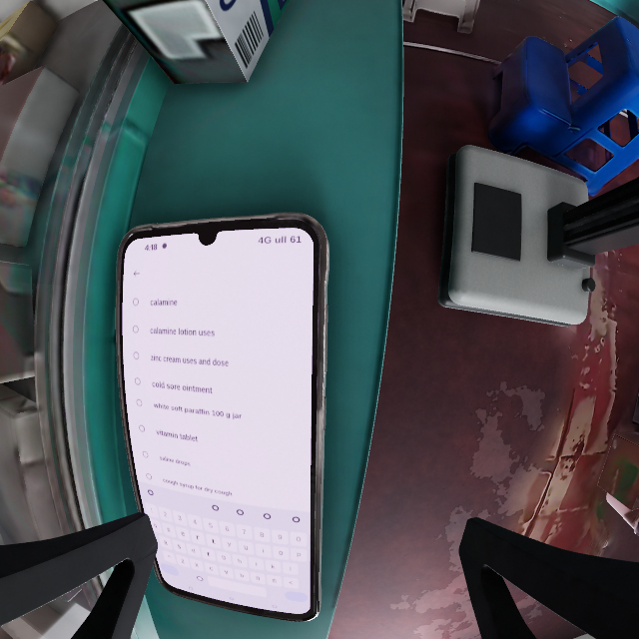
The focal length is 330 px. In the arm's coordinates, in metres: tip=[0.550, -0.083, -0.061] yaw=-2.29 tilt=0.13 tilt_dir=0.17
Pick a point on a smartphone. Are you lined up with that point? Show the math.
Smartphone: pixel (190, 337)
Going straight down, the gripper lands at: (315, 502)
Gap right in the image ≈ -0.041 m
Gap up in the image ≈ 0.054 m
Image right, in the arm's axes = (cos(yaw), sin(yaw)) = (cos(-2.29), sin(-2.29)) = (-0.659, -0.752)
Image up, in the arm's axes = (-sin(yaw), cos(yaw)) = (0.752, -0.659)
Move = gap right · image right + gap up · image up = -0.041 · (-0.659, -0.752) + 0.054 · (0.752, -0.659) = (0.068, -0.005) m
Goal = tip + move = (0.550, -0.083) + (0.068, -0.005) = (0.618, -0.088) m
Distance to move = √(0.068² + (-0.005)²) = 0.068 m
Lined up (within 0.02 m)? 0.068 ≥ 0.02, so no
